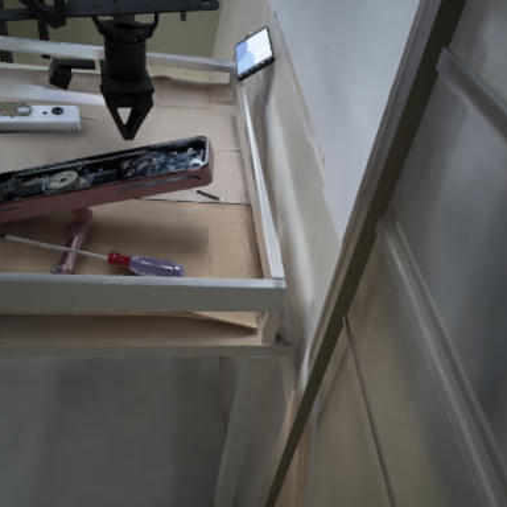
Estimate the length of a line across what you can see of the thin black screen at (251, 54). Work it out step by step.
Actual span ≈ 7.7 cm
Opposite edges: (236, 63), (271, 43)
Span in the image = sqrt((271 - 236)^2 + (63 - 43)^2) = 40 px
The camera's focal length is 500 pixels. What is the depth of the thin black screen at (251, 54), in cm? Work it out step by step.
Distance = focal length * actual span / span in the image = 500 * 7.7 / 40 = 96.2 cm
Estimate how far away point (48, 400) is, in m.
1.008
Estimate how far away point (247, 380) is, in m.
0.637
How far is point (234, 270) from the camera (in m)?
0.678
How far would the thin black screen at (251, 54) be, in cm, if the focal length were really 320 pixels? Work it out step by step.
Distance = focal length * actual span / span in the image = 320 * 7.7 / 40 = 61.6 cm
